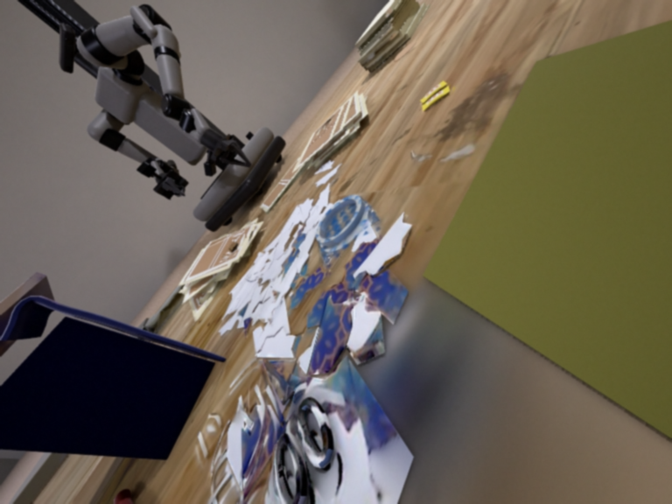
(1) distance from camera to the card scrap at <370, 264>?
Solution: roughly 10.4 in
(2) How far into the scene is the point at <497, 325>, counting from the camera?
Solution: roughly 5.9 in
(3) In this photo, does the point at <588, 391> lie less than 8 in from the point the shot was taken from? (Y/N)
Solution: Y
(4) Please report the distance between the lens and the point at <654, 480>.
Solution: roughly 3.4 in
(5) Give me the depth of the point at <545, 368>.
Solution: roughly 4.8 in
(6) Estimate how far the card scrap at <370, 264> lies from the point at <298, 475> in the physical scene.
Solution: roughly 7.7 in
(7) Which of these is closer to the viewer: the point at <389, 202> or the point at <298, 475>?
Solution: the point at <298, 475>
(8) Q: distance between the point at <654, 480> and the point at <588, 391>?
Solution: roughly 1.2 in
